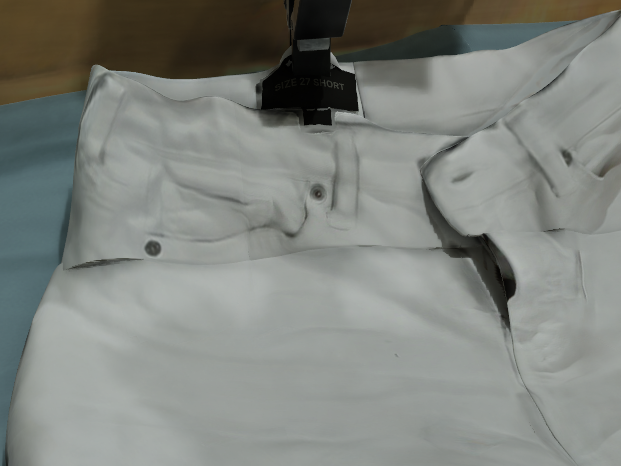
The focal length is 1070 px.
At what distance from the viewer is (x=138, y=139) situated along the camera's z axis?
0.584 metres

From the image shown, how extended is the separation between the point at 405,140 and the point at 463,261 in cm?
7.7

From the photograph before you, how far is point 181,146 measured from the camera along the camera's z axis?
594 mm

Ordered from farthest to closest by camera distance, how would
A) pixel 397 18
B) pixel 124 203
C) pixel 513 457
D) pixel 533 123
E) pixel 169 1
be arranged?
pixel 397 18 → pixel 169 1 → pixel 533 123 → pixel 124 203 → pixel 513 457

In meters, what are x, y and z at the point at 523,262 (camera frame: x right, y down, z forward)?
(0.118, 0.016, 0.603)

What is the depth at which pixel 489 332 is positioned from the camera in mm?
593

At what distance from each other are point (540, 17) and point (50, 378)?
49.9cm

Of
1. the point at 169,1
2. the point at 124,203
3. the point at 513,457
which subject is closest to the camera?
the point at 513,457

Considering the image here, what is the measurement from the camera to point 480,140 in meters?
0.632

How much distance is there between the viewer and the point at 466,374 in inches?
22.28

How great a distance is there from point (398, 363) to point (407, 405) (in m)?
0.035

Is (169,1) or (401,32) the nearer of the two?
(169,1)

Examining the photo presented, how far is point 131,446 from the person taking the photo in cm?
47.3

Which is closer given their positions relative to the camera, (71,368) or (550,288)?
(71,368)

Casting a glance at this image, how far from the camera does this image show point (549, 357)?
0.584 meters

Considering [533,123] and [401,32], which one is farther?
[401,32]

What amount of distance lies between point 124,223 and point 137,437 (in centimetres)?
14.3

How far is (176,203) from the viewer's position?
59.9 cm

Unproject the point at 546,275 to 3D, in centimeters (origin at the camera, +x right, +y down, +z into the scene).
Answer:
(13.0, 2.4, 60.4)

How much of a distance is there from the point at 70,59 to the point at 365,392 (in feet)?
1.183

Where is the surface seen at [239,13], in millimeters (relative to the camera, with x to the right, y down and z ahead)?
(-51, -158, 770)

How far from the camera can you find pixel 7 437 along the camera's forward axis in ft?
1.629

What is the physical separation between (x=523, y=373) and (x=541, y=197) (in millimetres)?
111
